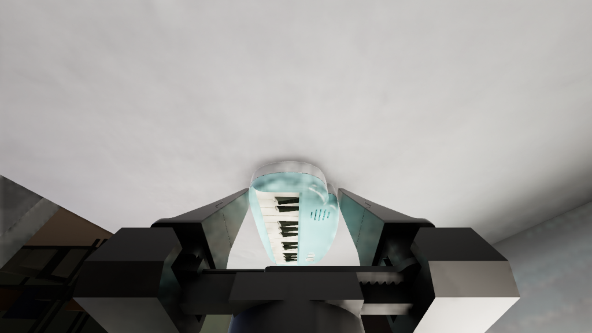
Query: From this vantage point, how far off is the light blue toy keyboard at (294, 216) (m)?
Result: 0.175 m
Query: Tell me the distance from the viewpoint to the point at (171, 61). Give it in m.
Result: 0.095 m
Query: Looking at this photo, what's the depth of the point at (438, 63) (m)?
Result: 0.095 m
